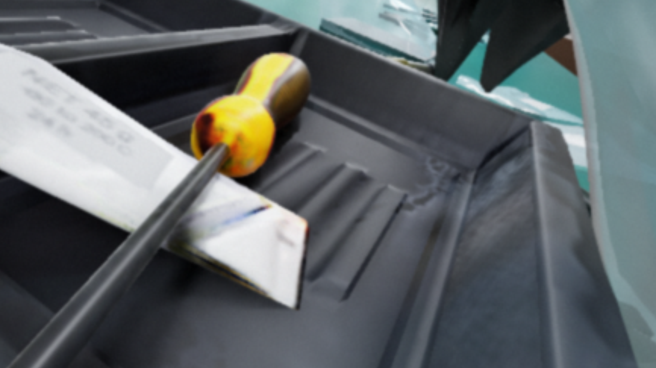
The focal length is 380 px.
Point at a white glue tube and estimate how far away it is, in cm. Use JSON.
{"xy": [100, 156], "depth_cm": 9.2}
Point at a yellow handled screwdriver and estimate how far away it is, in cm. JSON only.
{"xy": [252, 108], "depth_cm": 12.9}
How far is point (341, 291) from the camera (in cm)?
11.3
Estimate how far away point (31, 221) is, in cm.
10.5
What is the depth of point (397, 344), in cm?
10.1
